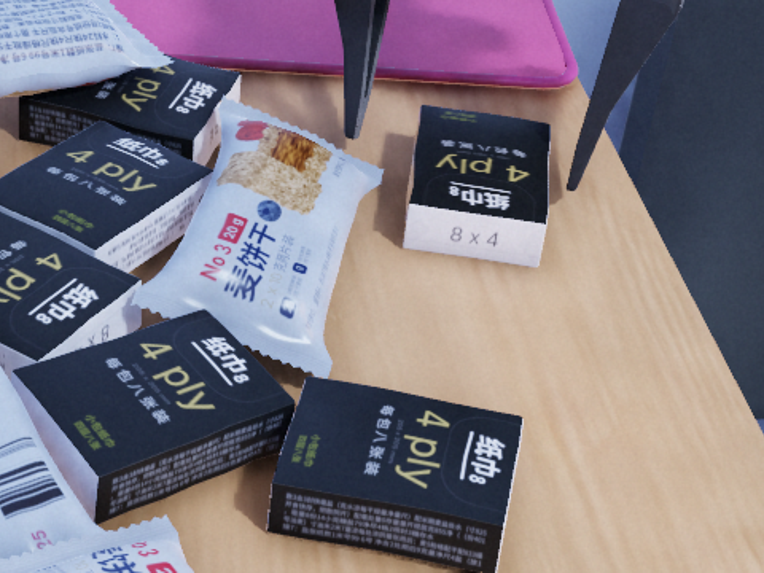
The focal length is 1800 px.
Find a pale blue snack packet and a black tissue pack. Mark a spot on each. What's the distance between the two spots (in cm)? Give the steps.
Pale blue snack packet: pixel (298, 223), depth ≈ 56.1 cm
Black tissue pack: pixel (491, 169), depth ≈ 61.5 cm
Difference across the image ≈ 6.4 cm
Depth difference = 61.5 - 56.1 = 5.4 cm
Distance = sqrt(difference across the image^2 + depth difference^2) = sqrt(6.4^2 + 5.4^2) = 8.4 cm
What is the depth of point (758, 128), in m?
1.123
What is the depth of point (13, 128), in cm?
62.8
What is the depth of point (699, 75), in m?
1.090
